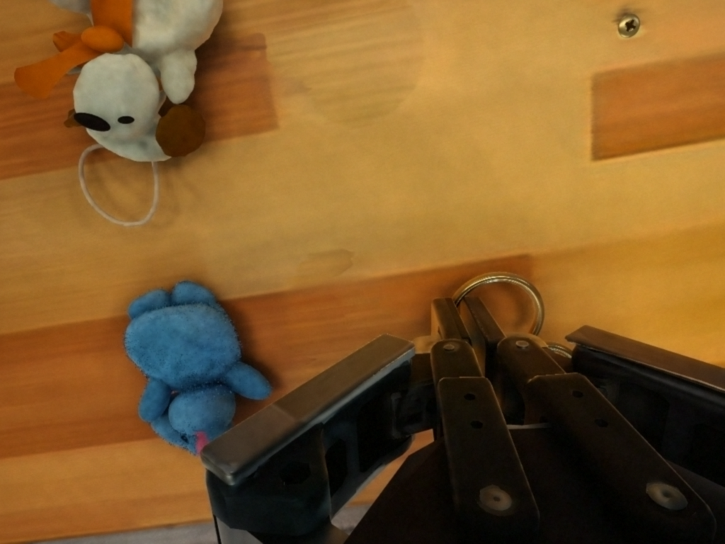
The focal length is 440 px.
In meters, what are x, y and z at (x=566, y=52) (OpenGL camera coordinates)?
(0.068, 0.073, -0.147)

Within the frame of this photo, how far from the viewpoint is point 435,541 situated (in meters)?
0.068

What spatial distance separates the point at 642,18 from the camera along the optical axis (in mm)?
144

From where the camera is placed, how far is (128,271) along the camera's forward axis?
17.4 cm

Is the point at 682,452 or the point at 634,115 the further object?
the point at 634,115

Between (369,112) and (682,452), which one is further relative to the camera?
(369,112)

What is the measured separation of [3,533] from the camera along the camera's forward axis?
0.719 feet

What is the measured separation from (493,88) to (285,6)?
0.074 m

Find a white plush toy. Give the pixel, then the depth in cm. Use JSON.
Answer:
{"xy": [139, 42], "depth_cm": 12.5}

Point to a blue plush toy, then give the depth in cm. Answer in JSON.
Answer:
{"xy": [189, 355], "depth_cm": 16.0}

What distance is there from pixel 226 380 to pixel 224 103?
0.104 meters

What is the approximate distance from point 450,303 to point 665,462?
89 mm

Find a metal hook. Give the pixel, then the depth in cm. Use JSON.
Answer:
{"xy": [531, 292], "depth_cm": 16.1}

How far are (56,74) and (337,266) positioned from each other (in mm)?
104

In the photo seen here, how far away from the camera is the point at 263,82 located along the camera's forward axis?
152 millimetres

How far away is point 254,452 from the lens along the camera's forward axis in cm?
8.1

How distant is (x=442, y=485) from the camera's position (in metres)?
0.080

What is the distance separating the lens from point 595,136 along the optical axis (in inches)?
6.13

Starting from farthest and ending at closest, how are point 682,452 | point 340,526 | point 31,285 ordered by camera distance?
point 340,526, point 31,285, point 682,452

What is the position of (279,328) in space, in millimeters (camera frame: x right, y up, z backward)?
(-34, -23, -181)
